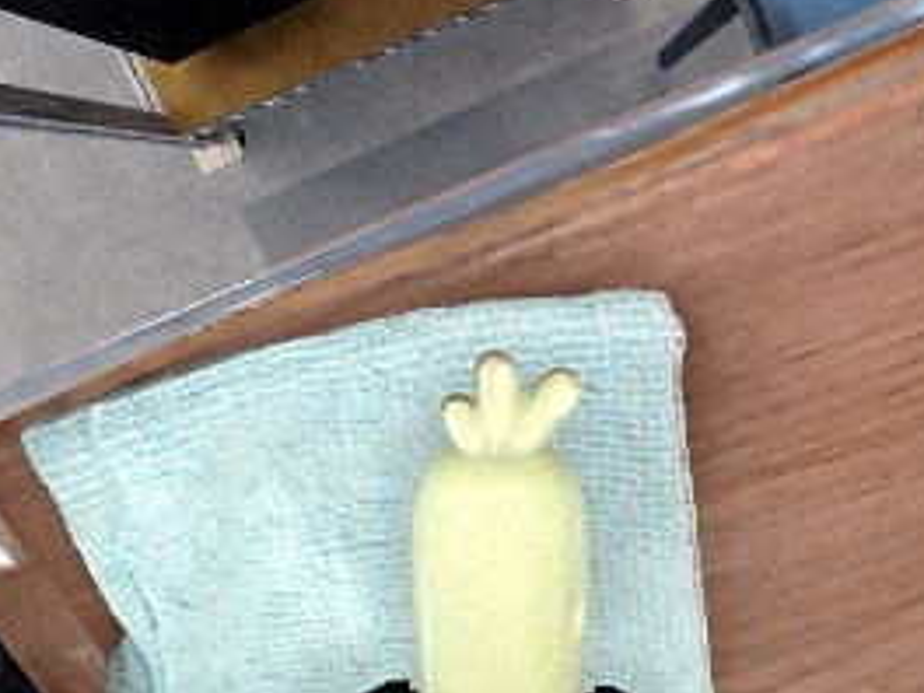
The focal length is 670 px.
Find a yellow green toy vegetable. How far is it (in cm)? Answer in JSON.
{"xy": [533, 579], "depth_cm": 7.6}
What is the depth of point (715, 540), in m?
0.126
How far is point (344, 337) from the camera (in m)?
0.107
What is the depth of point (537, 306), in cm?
10.3
